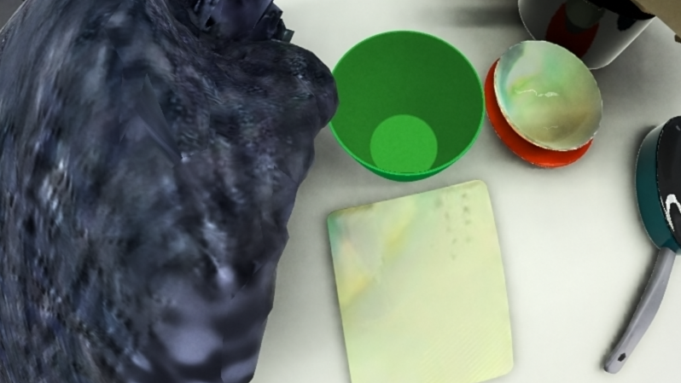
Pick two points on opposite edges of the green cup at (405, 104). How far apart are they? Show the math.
True size: about 7.9 cm
Edges: (350, 48), (459, 158)
Apparent size = sqrt((459 - 350)^2 + (158 - 48)^2) = 155 px
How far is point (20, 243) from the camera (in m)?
0.073
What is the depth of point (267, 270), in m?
0.083
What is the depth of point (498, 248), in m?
0.178
